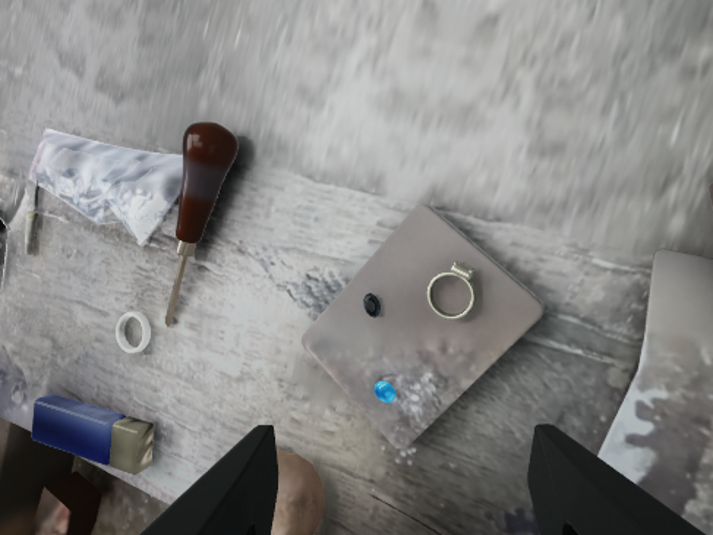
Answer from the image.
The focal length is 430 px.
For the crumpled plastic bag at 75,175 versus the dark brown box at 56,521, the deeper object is the dark brown box.
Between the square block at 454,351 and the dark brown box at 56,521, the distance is 38.9 centimetres.
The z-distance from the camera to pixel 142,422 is 23.3 centimetres.
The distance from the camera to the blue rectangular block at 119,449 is 23.0 centimetres.
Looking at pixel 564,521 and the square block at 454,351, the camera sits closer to pixel 564,521.
